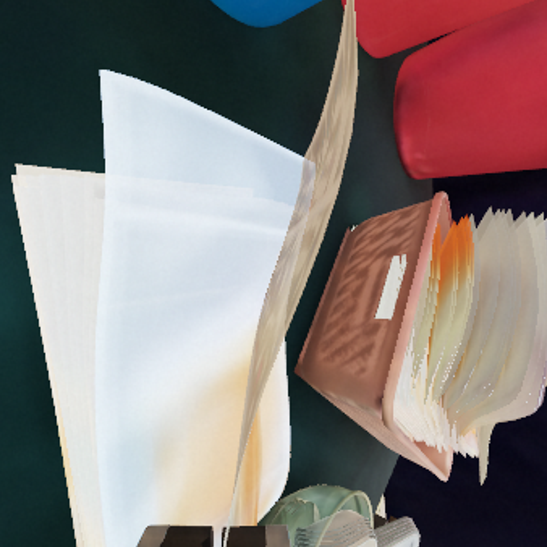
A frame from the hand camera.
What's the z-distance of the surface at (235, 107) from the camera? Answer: Approximately 0.211 metres.
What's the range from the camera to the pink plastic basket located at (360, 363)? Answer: Approximately 0.222 metres.
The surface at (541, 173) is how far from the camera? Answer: Approximately 0.541 metres.
